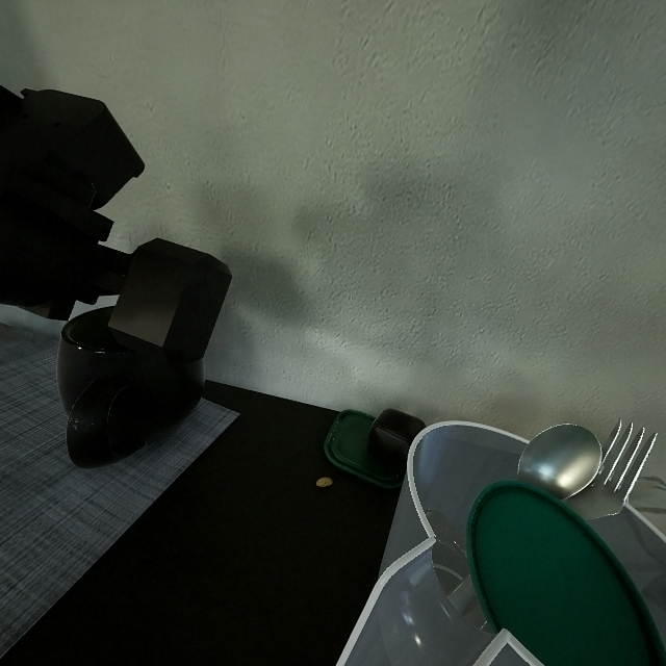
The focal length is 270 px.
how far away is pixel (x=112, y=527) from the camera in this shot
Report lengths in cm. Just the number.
19.1

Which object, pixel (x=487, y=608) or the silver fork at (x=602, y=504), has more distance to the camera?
silver fork at (x=602, y=504)

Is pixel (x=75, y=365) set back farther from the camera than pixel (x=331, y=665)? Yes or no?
Yes

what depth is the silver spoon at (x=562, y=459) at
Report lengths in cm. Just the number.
17.2

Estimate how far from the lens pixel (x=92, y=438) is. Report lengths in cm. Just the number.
17.2

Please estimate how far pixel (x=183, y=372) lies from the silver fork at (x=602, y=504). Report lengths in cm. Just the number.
29.6

